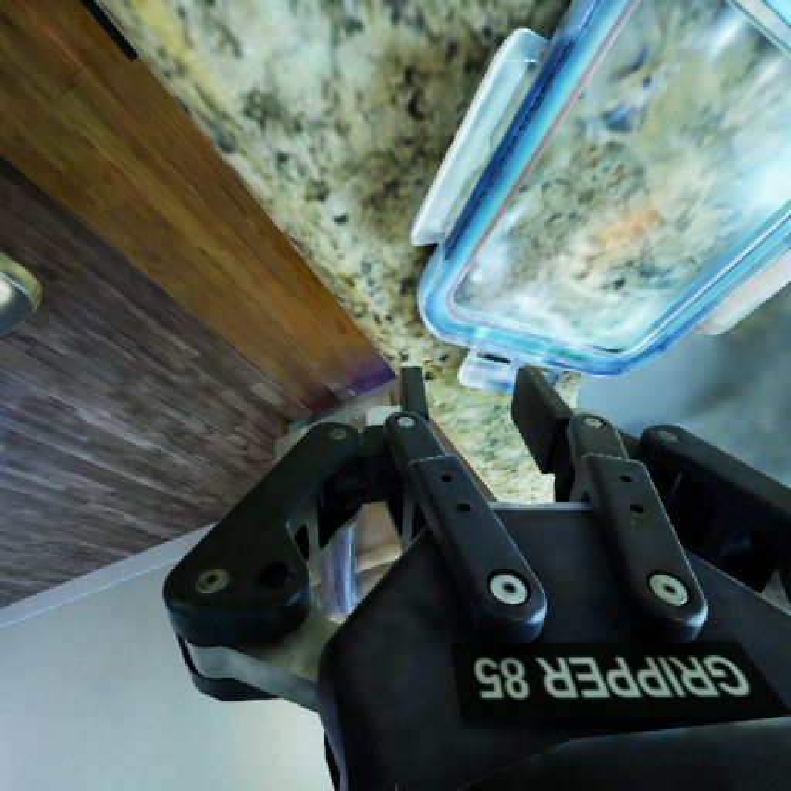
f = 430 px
Q: For the point at 175,47, what's the left/right correction for the gripper? A rough figure will do.
A: left 0.09 m
Q: State the gripper-frame displacement from the fingertips to the point at 777,257. A rough figure will do.
A: right 0.18 m, up 0.03 m and forward 0.08 m
Q: What's the approach distance from the fingertips to the point at 482,430? A rough figure will do.
A: approximately 0.13 m
Q: In the eye-in-hand camera, how far vertically is the point at 175,47 from the gripper's approach line? A rough figure will do.
A: up 0.11 m
Q: Q: in the gripper's frame, how should the end effector translate to align with the point at 482,430? A rough figure will do.
A: right 0.04 m and down 0.10 m
Q: What is the forward (approach-axis) distance from the jaw tips to the point at 175,47? A rough figure will do.
A: approximately 0.02 m
